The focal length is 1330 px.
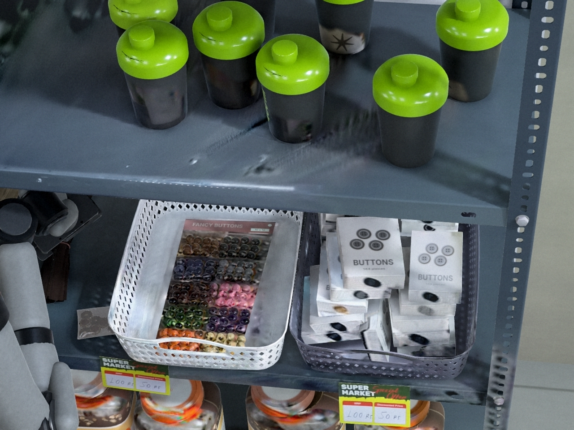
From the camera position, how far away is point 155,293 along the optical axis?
2006 millimetres

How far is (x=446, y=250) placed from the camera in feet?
6.12

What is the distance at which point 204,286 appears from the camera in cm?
200.0

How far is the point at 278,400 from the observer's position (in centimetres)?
203.8

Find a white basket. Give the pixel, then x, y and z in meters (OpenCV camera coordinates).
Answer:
(167, 231), at (-0.189, 0.026, 2.096)

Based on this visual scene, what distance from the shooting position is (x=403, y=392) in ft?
6.17

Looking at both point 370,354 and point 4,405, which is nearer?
point 4,405

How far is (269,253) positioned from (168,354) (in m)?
0.26

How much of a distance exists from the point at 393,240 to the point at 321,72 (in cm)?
35.2

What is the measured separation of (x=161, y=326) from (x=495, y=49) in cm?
65.9

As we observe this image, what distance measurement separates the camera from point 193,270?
2.02 m

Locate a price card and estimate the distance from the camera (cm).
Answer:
(129, 369), 193.5 cm

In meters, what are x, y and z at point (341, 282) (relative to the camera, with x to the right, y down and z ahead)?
(0.076, 0.094, 1.838)

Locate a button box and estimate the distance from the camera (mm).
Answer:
(365, 268), 1818 mm

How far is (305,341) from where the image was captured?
1.90 meters

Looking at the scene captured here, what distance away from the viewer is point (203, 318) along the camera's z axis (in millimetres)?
1967

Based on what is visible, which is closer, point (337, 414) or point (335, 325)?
point (335, 325)

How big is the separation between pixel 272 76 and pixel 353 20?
201 millimetres

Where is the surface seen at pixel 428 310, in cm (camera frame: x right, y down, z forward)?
(19.6, 13.3, 184.3)

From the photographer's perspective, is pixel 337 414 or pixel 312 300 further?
pixel 337 414
